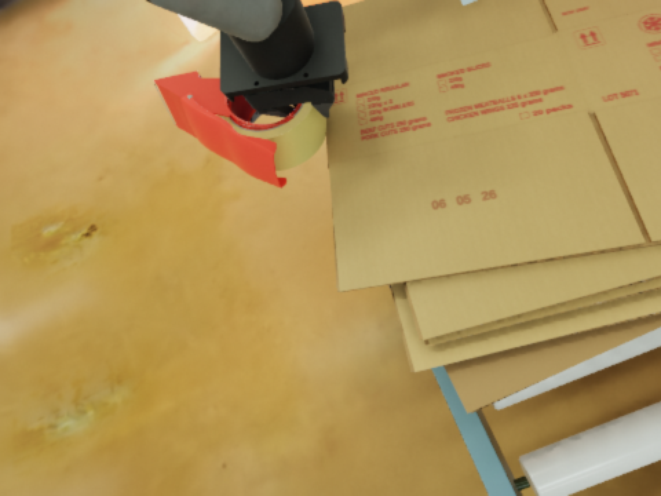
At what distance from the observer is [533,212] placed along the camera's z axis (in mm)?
299

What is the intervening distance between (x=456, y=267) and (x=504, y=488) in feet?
0.881

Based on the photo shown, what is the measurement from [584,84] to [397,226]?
21.8 centimetres

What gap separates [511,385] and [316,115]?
292 millimetres

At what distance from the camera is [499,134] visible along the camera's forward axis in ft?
1.099

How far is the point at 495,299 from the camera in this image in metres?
0.288

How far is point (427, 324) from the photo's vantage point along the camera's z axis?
29.6cm

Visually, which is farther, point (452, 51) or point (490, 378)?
point (452, 51)

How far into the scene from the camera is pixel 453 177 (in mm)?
332

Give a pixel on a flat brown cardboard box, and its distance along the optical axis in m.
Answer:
[486, 292], 0.292 m

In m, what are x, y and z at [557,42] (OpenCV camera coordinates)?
(0.224, -0.203, 0.356)

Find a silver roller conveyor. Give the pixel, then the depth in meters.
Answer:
(601,463), 0.385 meters

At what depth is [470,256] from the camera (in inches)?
11.83

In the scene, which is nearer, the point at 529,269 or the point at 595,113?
the point at 529,269

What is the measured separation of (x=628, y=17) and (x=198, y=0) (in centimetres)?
39.3

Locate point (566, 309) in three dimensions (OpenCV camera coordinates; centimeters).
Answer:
(18.2, 4.7, 27.6)

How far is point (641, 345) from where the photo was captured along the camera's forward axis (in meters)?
0.417

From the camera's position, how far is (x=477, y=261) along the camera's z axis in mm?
298

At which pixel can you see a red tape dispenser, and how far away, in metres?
(280, 149), 0.360 metres

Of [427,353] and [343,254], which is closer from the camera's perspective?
[427,353]
